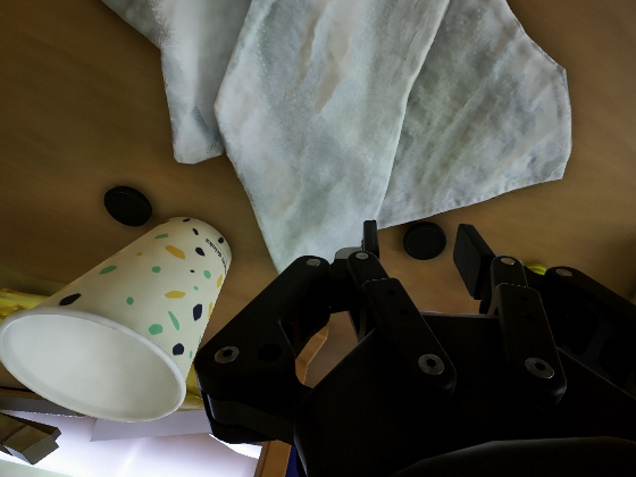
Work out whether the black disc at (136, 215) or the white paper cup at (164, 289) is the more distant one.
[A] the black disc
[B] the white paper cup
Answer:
[A]
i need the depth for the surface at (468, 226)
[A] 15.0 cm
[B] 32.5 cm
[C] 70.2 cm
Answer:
[A]
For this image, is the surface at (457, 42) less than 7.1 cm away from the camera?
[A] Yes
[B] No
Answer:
[B]
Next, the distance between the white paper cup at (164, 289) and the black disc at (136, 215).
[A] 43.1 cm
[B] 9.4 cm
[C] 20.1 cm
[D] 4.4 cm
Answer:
[B]
